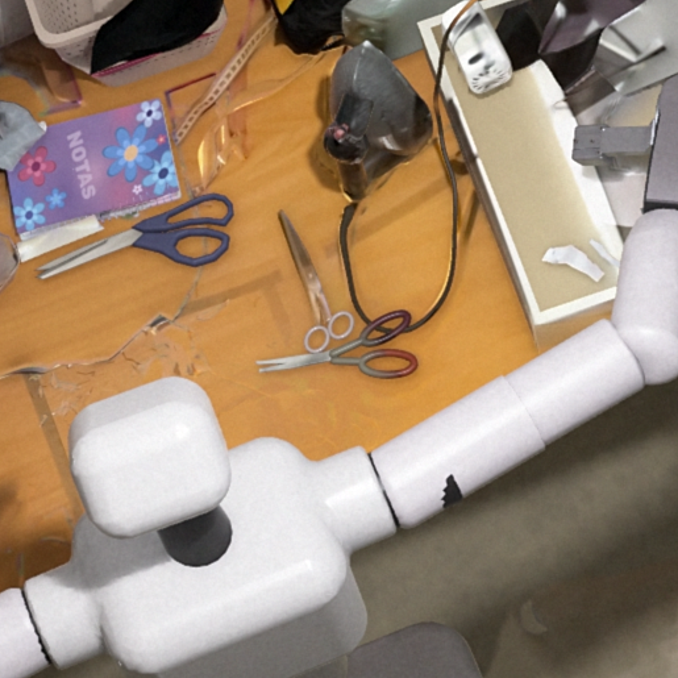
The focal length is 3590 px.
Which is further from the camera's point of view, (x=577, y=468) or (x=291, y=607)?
(x=577, y=468)

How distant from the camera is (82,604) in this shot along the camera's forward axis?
3658 millimetres

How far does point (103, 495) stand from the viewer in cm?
348.7

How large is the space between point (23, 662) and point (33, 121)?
3.117 ft

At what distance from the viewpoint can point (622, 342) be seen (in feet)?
12.134

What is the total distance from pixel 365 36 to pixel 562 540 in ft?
2.970

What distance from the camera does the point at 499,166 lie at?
432.7 cm

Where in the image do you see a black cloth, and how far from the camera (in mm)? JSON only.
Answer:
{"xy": [136, 32], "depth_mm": 4217}

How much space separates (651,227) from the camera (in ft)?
12.430

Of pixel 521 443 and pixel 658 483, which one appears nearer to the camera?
pixel 521 443

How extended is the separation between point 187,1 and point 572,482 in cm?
108.0

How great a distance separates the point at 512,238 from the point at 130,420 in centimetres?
91.3

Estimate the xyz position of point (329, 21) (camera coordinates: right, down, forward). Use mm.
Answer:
(-11, -386, 4374)

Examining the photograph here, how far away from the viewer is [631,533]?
494.6 cm

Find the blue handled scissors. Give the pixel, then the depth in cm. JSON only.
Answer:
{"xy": [144, 232], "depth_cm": 436.1}

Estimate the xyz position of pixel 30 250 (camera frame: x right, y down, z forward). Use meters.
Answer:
(-0.373, -0.107, 4.346)

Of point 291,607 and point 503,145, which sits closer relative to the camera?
point 291,607

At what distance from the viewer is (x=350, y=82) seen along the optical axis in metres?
4.175

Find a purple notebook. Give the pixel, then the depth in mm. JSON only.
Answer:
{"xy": [88, 173], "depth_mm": 4389}

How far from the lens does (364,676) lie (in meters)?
4.636

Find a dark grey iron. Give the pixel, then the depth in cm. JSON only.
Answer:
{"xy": [389, 137], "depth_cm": 425.4}
